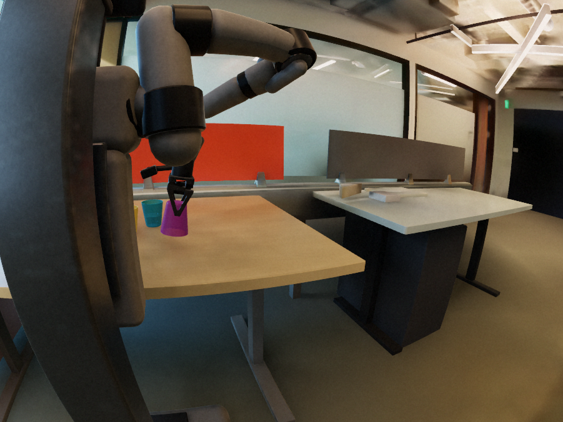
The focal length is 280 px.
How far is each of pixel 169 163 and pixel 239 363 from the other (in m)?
1.184

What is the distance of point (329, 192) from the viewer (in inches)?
64.30

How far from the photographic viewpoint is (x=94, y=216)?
287 mm

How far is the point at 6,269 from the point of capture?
18.6 centimetres

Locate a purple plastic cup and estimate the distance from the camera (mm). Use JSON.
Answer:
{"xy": [170, 223], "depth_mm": 688}

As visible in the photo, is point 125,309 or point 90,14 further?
point 125,309

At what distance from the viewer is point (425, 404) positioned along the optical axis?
92.0 centimetres

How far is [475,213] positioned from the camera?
120.6 centimetres

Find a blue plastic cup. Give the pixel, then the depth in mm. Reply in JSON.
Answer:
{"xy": [150, 208], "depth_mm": 863}

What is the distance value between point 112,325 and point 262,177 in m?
1.316

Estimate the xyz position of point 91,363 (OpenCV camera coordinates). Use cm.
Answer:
(-22.0, 18.0, 24.2)

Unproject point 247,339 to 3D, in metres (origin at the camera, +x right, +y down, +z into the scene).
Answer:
(-0.181, 0.682, 1.380)

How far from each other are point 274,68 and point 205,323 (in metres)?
1.453

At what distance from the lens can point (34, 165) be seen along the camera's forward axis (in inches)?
7.21

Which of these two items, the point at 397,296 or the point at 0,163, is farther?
the point at 397,296

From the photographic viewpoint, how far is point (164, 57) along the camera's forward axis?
322 millimetres

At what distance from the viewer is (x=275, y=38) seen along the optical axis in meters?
0.424

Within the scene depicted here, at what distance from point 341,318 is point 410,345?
468 mm

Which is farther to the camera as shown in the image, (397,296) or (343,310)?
(343,310)
